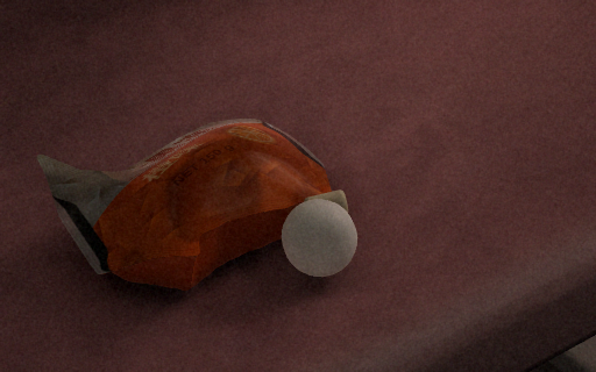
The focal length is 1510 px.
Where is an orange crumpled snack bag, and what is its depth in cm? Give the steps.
Position in the image: (172, 199)
Edge pixels: (67, 231), (329, 181)
Span in the image = √((329 - 67)² + (231 - 181)²) = 267 px
Real span ≈ 9.3 cm
Distance from the camera = focal length × real span / span in the image = 1510 × 9.3 / 267 = 52.6 cm
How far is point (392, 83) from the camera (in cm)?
60.2
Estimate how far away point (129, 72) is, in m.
0.648
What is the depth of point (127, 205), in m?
0.516
